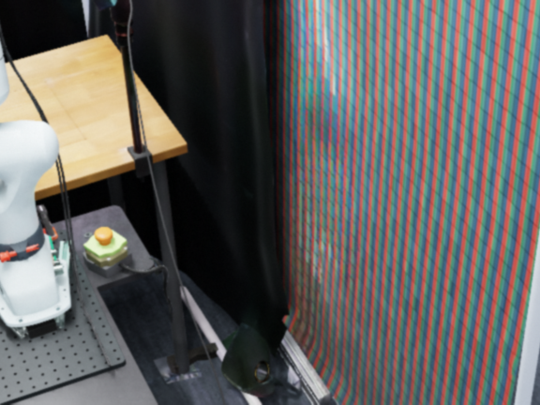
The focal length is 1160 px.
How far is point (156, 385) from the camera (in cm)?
343.7
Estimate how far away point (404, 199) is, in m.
2.457
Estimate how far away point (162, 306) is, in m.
3.695
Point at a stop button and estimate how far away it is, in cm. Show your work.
Pixel: (97, 251)
Edges: (90, 270), (123, 237)
Apparent size = sqrt((123 - 90)^2 + (270 - 237)^2) = 47 px
Real size ≈ 10.5 cm
Depth = focal length * real size / apparent size = 1160 * 10.5 / 47 = 259.1 cm
